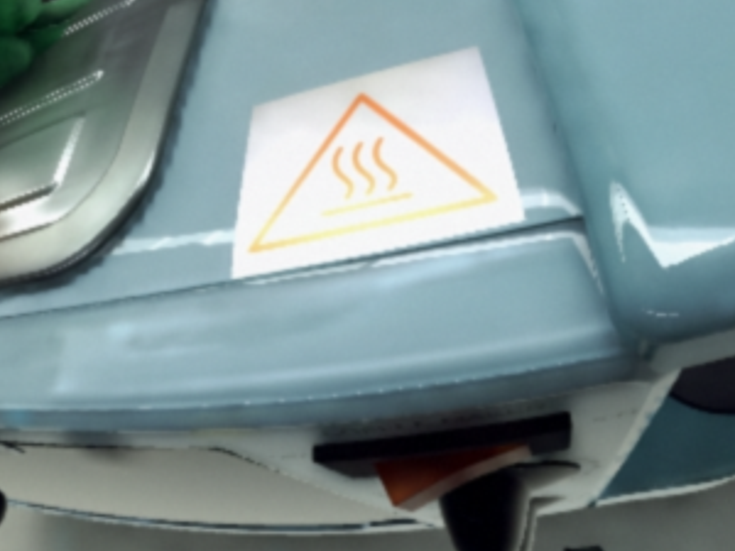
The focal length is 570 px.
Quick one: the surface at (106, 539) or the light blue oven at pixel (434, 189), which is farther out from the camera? The surface at (106, 539) lies farther out.
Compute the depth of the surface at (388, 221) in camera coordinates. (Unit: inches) It's 2.5 in away.
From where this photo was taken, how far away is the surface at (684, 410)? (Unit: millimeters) It's about 184 mm away.
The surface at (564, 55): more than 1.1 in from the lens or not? Yep.
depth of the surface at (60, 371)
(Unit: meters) The camera is 0.070 m from the surface at (60, 371).
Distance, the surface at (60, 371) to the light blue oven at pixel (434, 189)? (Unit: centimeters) Straight line: 5.5 cm.
